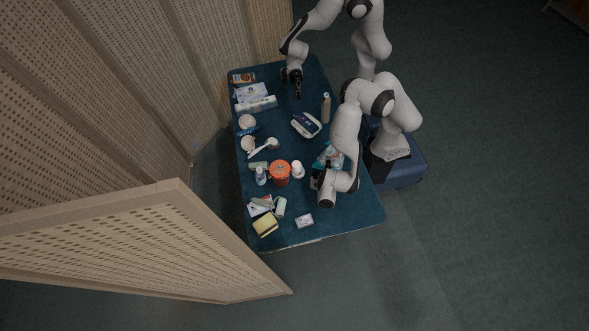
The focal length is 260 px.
What's the z-distance of the roller @ (281,207) from the camera, in m?
Answer:
1.31
Ranking the tissue pack @ (262,92) and the yellow sponge-like box @ (269,221) by distance from the camera, which comes out farther?
Answer:
tissue pack
how far is the tissue pack @ (262,92) from the yellow sponge-like box @ (269,221) in real life
Answer in m.
Answer:
0.86
Please determine how far apart pixel (132,240) and the dark blue box @ (300,119) are. Answer in m.
Answer:
1.16
Please verify whether the lens is less than 2.7 m from the dark blue box @ (300,119). Answer yes or no.
Answer:
Yes
Determine whether pixel (33,23) is positioned farther from the camera than pixel (409,181). Answer yes or no.
Answer:
No
